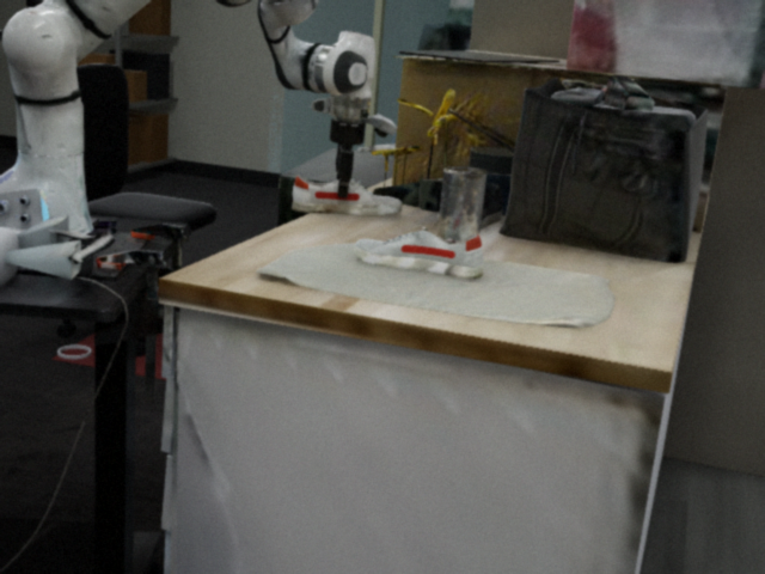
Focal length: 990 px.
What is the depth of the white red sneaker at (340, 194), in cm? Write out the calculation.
Actual span: about 23.4 cm
Opposite edges: (293, 192), (397, 198)
Span in the image = sqrt((397 - 293)^2 + (198 - 192)^2) = 104 px
Distance from the camera = focal length * actual span / span in the image = 990 * 23.4 / 104 = 222.8 cm
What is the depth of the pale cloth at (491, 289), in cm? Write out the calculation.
Actual span: about 59.0 cm
Opposite edges: (276, 260), (614, 306)
Span in the image = sqrt((614 - 276)^2 + (306 - 260)^2) = 341 px
Distance from the camera = focal length * actual span / span in the image = 990 * 59.0 / 341 = 171.3 cm
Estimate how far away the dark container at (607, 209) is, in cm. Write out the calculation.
Actual span: about 40.1 cm
Opposite edges: (514, 153), (700, 187)
Span in the image = sqrt((700 - 514)^2 + (187 - 153)^2) = 189 px
Distance from the camera = focal length * actual span / span in the image = 990 * 40.1 / 189 = 210.0 cm
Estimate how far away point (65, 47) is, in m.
1.61
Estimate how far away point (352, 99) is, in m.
2.10
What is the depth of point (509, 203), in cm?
208.4
